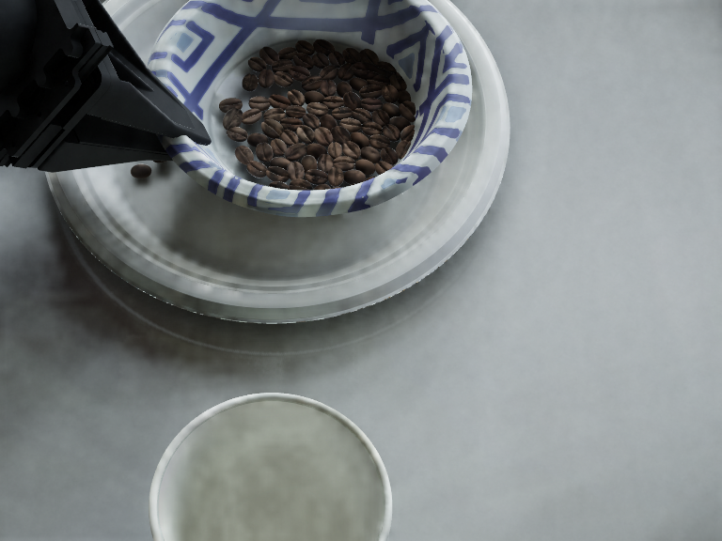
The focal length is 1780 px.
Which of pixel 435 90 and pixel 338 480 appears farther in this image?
pixel 435 90

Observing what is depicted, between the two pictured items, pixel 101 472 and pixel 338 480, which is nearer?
pixel 338 480

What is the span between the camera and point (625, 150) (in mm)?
868

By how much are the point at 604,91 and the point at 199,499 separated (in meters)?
0.32

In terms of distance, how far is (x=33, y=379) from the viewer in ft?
2.61

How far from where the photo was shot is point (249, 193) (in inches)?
31.10

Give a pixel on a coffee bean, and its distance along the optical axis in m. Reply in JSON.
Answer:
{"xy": [328, 127], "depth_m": 0.849}

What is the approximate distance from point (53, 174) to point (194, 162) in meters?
0.08

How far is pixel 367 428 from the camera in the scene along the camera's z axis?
788 mm

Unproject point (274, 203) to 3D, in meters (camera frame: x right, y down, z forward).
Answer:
(-0.038, -0.030, 0.789)

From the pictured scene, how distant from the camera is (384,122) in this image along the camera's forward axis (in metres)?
0.85

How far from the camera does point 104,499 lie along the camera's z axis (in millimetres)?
768

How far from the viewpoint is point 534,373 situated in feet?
2.64

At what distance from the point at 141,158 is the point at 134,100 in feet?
0.15

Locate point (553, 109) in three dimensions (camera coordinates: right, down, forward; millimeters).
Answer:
(95, -80, 880)

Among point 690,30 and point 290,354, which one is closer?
point 290,354

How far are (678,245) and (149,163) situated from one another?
25.5cm

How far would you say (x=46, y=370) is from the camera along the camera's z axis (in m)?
0.80
